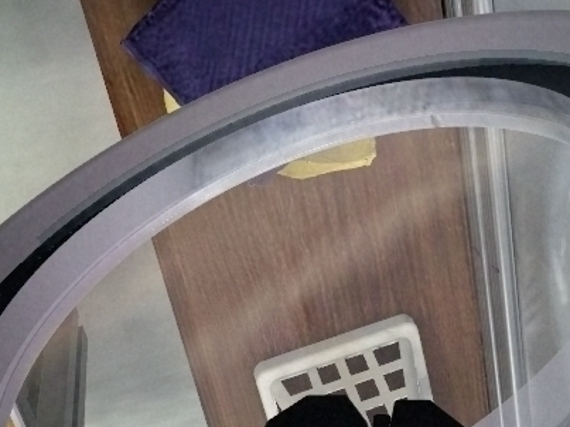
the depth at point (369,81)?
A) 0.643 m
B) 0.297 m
B)
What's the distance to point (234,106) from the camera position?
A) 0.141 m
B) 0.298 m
B)
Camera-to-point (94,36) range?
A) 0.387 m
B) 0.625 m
A)
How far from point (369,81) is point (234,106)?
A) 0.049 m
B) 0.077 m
A)
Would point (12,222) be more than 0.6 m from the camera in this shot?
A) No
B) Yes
A)
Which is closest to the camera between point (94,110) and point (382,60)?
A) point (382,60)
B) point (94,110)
A)
